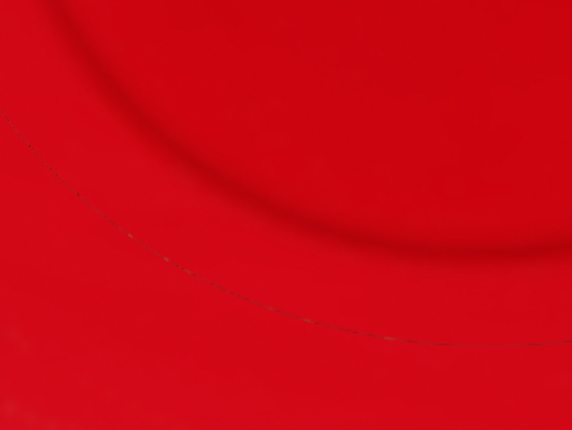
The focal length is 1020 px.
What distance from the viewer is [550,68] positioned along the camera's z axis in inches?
3.89

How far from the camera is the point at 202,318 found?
9.1cm

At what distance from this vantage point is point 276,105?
4.11 inches

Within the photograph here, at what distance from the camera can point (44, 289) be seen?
3.44 inches

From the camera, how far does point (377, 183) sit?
0.102m

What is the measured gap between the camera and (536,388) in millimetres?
84

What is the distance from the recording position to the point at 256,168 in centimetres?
10.5

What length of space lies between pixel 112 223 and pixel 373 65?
30mm

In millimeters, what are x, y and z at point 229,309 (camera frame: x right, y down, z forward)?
(-5, 8, 93)

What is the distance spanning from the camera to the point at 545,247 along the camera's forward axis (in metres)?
0.098

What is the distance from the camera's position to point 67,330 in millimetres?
84

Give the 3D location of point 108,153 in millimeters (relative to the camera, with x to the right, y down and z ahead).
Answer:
(-18, -6, 103)

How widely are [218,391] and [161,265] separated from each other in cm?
1.7

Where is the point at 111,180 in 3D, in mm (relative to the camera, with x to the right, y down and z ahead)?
(-17, -3, 101)
